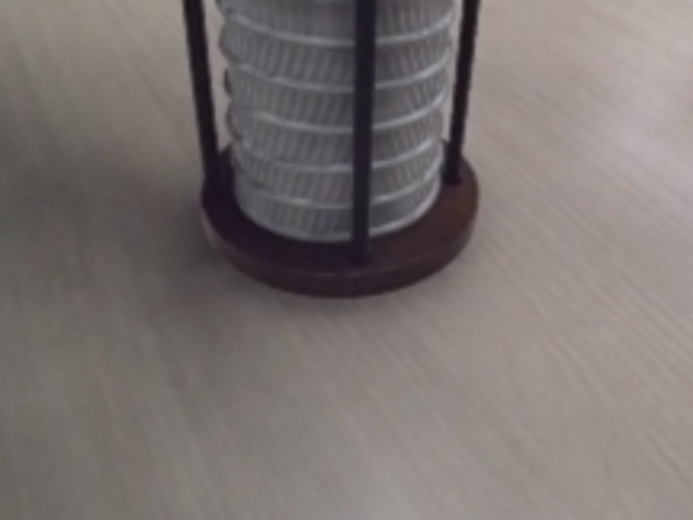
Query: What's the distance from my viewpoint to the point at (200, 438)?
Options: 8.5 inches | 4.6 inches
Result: 8.5 inches
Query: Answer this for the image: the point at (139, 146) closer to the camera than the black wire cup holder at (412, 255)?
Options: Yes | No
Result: No
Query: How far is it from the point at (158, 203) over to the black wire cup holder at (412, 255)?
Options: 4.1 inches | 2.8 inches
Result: 4.1 inches
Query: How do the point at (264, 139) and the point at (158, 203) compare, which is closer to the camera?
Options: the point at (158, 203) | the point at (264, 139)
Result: the point at (264, 139)
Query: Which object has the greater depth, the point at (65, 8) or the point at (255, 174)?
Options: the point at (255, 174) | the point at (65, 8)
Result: the point at (65, 8)
